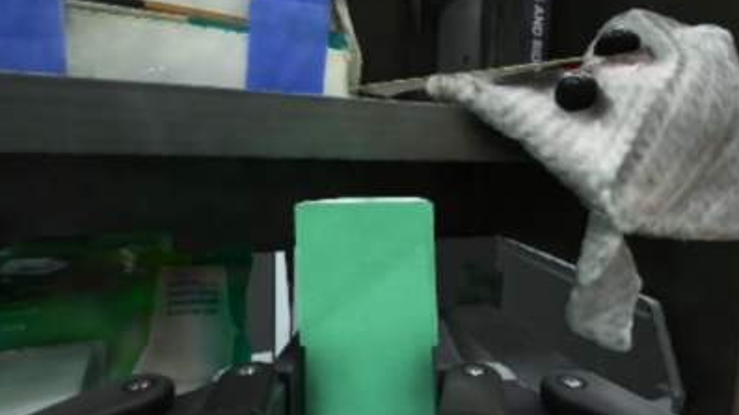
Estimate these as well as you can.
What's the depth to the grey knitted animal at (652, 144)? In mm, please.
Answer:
142 millimetres.
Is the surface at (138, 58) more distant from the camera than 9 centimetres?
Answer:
Yep.
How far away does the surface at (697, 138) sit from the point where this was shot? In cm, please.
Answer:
14.3 centimetres.
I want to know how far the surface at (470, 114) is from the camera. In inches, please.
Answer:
6.5 inches.
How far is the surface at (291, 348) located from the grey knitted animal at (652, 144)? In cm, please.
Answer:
15.5 centimetres.
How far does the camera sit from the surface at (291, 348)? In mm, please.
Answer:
101 millimetres.
